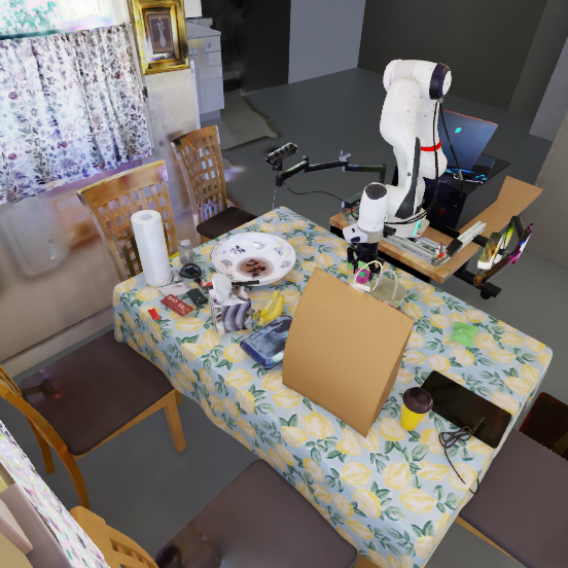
Is the distance from the camera to the black tablet at (464, 402) greater than the distance to the large white patterned bowl at (227, 259)? (yes/no)
no
Straight-line distance, the black tablet at (464, 402) to the surface at (146, 376)?
about 1.16 metres
Depth check: is the brown paper bag at (332, 317) in front of the chair at (523, 493) from the camera's point of view? (yes/no)
yes
